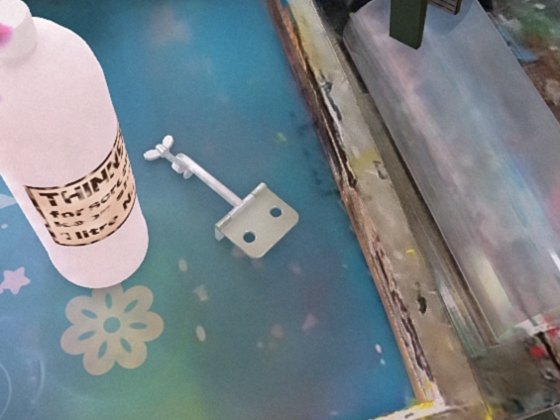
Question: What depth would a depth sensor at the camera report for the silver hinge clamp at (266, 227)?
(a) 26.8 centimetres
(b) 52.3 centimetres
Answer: (b) 52.3 centimetres

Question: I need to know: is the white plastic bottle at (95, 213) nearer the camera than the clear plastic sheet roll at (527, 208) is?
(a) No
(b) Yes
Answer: (b) Yes

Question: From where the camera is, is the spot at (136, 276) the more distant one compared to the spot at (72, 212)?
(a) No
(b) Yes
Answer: (b) Yes

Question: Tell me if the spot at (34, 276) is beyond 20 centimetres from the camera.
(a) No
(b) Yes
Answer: (b) Yes

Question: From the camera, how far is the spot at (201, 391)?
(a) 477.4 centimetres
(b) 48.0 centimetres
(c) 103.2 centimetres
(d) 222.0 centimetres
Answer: (b) 48.0 centimetres

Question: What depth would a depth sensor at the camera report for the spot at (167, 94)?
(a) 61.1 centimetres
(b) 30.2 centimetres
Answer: (a) 61.1 centimetres

